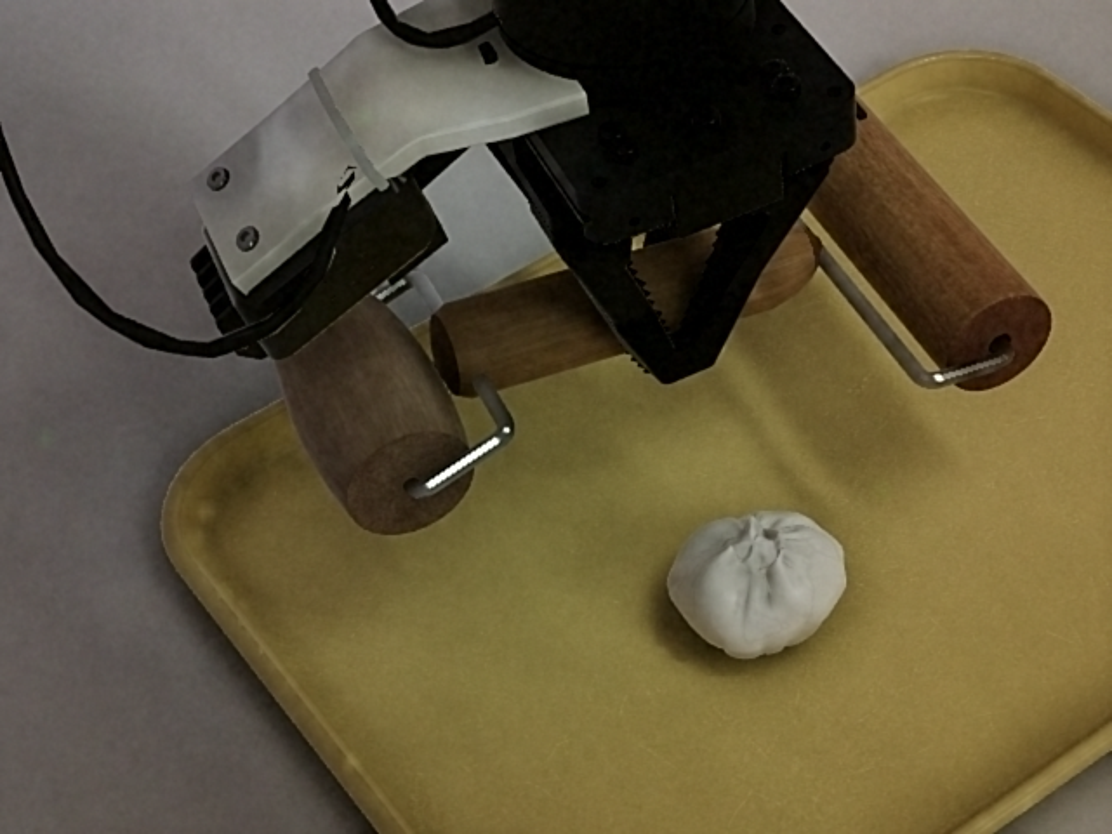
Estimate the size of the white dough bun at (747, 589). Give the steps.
Actual size ≈ 4.0 cm
Opposite edges: (707, 640), (806, 517)
Size in pixels = √((806 - 707)² + (640 - 517)²) = 158 px
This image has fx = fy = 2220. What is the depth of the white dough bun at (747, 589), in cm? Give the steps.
Distance = focal length · actual size / size in pixels = 2220 · 4.0 / 158 = 56.2 cm
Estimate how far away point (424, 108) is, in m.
0.474
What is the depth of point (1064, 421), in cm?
59.5
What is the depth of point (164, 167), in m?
0.705
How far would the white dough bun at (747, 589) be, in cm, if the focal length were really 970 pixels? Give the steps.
Distance = focal length · actual size / size in pixels = 970 · 4.0 / 158 = 24.6 cm
